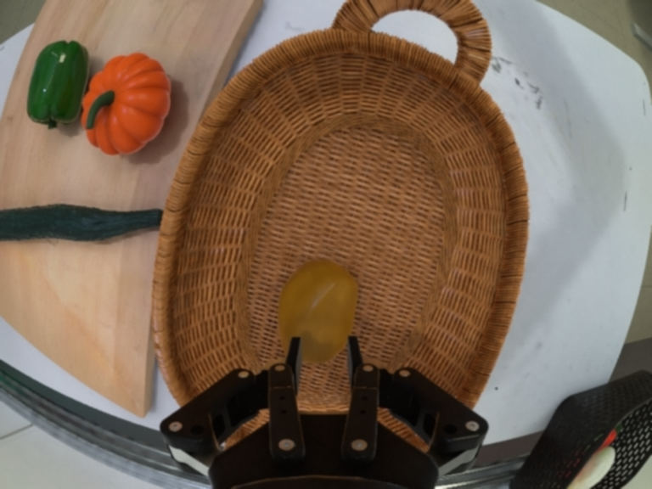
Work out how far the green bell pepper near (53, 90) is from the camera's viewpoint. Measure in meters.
0.164 meters
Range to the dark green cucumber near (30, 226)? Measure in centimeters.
20.3 centimeters
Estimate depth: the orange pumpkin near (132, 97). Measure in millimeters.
168 millimeters
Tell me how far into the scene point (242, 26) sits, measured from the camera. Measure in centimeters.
21.3 centimeters
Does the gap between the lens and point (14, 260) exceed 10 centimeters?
yep
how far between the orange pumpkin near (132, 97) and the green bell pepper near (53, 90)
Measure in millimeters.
111 millimeters
